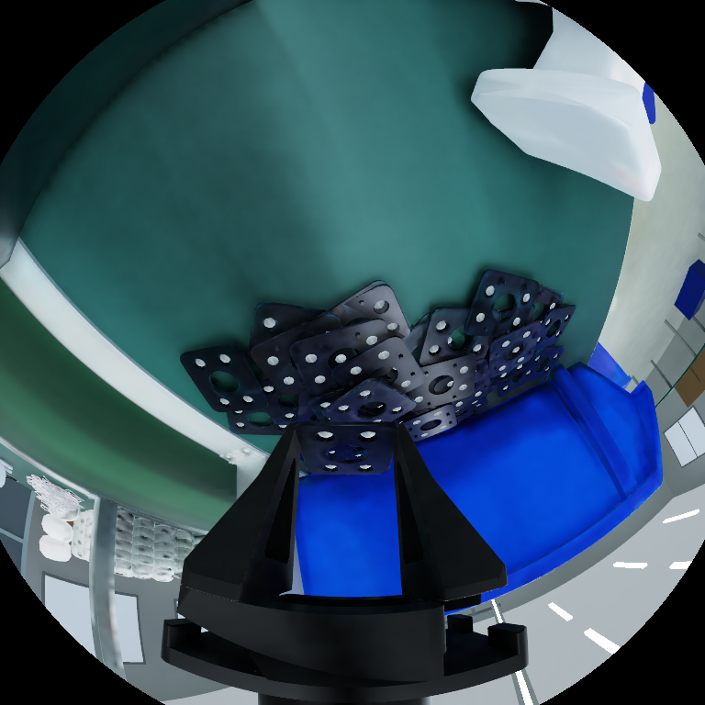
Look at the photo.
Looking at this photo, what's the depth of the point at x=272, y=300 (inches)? 5.5in
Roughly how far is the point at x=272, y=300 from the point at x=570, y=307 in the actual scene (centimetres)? 23.2cm
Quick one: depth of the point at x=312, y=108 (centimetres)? 7.7cm
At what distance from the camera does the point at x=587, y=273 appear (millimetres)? 165mm
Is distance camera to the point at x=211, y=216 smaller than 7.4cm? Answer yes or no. no
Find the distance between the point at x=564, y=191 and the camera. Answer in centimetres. 11.4cm
